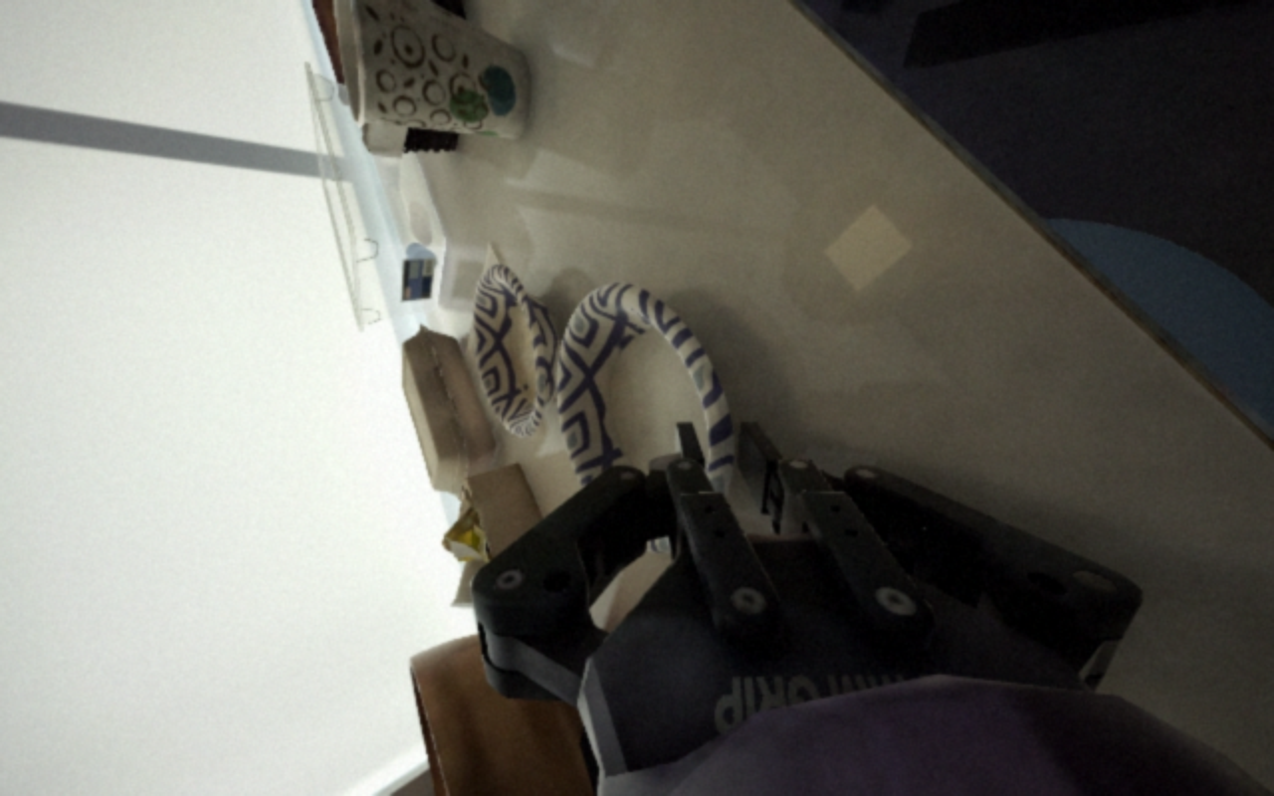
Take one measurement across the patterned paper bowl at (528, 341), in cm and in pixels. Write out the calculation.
Physical size ~ 13.8 cm
Opposite edges: (516, 277), (516, 435)
Size in pixels = 435 - 277 = 158 px
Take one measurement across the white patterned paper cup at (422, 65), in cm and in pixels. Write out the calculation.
Physical size ~ 13.5 cm
Opposite edges: (340, 59), (529, 74)
Size in pixels = sqrt((529 - 340)**2 + (74 - 59)**2) = 190 px
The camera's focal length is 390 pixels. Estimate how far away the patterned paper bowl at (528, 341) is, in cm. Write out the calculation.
Depth = focal length * physical size / size in pixels = 390 * 13.8 / 158 = 34.1 cm
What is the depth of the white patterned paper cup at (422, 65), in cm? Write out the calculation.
Depth = focal length * physical size / size in pixels = 390 * 13.5 / 190 = 27.7 cm
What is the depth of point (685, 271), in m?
0.207
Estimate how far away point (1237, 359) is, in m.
0.269
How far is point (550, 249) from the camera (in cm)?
31.8
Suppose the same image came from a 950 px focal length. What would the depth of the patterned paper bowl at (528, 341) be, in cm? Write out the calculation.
Depth = focal length * physical size / size in pixels = 950 * 13.8 / 158 = 83.0 cm
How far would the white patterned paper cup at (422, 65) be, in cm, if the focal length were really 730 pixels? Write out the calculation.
Depth = focal length * physical size / size in pixels = 730 * 13.5 / 190 = 51.9 cm
